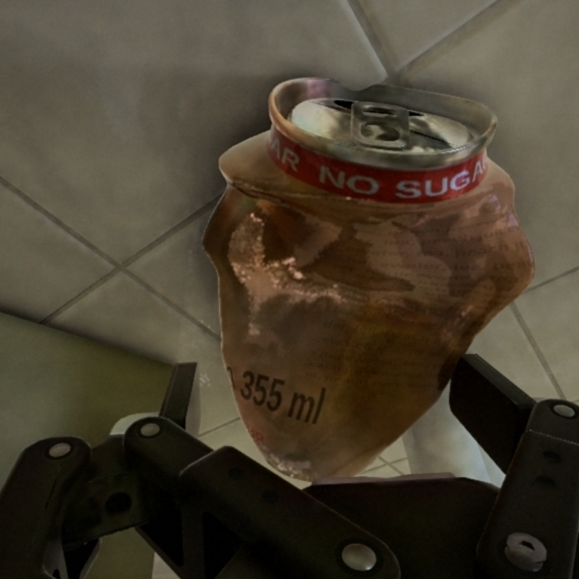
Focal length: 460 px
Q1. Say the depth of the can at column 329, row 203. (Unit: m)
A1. 0.102 meters, roughly.

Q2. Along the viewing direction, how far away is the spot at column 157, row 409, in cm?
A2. Depth: 19.3 centimeters.

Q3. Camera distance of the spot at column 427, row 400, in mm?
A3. The depth is 165 millimeters.

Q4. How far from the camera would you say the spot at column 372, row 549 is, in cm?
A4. The camera is 6.8 centimeters from the spot at column 372, row 549.

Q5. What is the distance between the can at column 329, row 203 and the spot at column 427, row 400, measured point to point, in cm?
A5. It comes to 9.4 centimeters.

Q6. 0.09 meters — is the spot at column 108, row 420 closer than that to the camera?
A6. no

